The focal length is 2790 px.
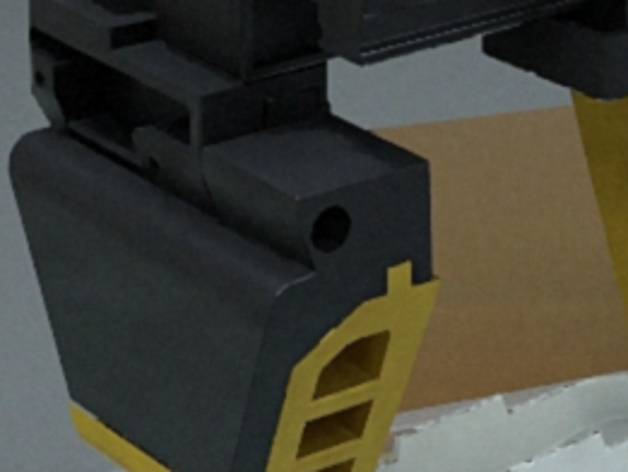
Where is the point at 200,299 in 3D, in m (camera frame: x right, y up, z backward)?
(-0.014, -0.008, -0.338)

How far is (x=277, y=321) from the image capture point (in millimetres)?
329

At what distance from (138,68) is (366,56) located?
34mm

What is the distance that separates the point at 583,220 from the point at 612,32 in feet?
2.504

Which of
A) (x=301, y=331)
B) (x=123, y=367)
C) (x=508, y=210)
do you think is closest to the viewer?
(x=301, y=331)

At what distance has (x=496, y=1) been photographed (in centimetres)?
33.6

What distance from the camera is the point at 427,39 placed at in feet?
1.089

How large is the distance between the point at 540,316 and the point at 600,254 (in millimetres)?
70

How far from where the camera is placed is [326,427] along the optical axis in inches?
14.18

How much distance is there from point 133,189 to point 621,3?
66 mm

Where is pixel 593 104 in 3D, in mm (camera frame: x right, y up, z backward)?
(42, 20, -421)

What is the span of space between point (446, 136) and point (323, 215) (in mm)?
889

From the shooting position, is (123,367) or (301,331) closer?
(301,331)

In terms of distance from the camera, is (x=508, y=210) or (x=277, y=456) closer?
(x=277, y=456)

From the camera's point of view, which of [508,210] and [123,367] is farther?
[508,210]

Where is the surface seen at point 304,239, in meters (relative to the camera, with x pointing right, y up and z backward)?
(-0.001, 0.000, -0.327)

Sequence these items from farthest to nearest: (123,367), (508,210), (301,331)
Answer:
(508,210) → (123,367) → (301,331)

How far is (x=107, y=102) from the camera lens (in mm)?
371

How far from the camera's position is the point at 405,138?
1221 millimetres

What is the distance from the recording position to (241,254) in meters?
0.336

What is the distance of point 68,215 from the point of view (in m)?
0.360

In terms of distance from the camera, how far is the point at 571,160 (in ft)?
3.864
